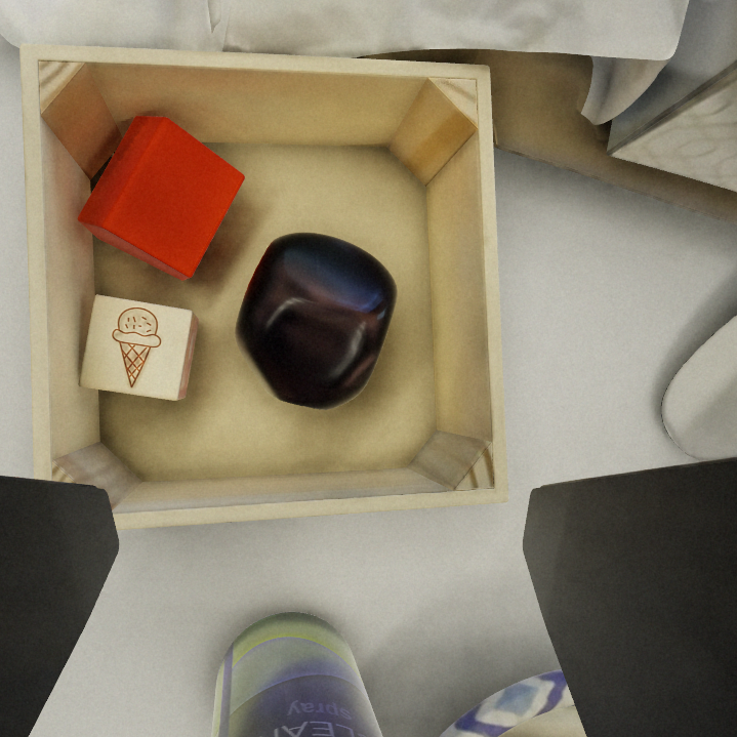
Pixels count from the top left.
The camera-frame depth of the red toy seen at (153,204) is 19.8 cm.
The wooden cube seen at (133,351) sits 20.1 cm from the camera.
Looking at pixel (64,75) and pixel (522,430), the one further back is pixel (522,430).
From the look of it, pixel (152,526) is 17.4 cm from the camera.
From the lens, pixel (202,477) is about 23.2 cm away.
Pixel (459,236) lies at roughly 21.3 cm from the camera.
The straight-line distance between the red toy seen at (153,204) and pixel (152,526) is 9.7 cm.
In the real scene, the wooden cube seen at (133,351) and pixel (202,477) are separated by 5.6 cm, point to point.
